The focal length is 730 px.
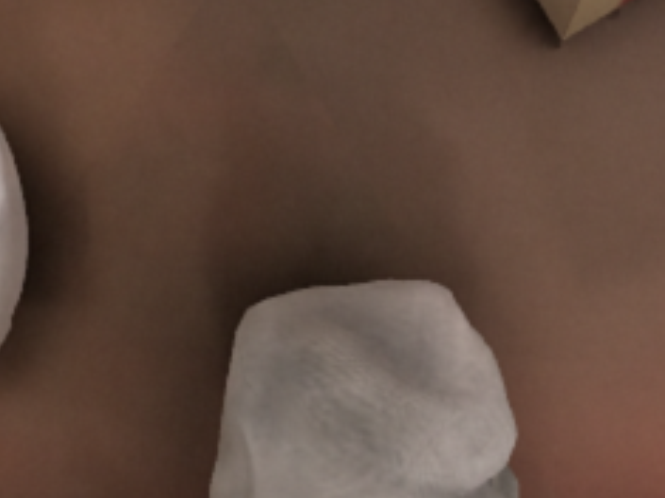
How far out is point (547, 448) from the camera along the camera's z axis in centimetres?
12.3

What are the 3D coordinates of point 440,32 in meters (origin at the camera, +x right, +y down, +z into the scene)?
(0.018, -0.034, 0.127)

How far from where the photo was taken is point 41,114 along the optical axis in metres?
0.130

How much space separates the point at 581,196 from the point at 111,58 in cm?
8.2

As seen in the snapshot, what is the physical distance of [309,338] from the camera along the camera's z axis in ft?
0.310

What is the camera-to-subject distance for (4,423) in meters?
0.128

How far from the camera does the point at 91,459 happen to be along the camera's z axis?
127mm

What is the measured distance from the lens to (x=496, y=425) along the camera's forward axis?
0.092m

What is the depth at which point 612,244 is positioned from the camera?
0.407 feet

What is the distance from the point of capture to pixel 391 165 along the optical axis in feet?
0.415

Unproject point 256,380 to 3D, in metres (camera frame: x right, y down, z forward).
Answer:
(-0.009, 0.017, 0.090)

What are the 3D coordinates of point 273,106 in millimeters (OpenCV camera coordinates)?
(-10, -22, 128)

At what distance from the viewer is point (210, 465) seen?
0.126m
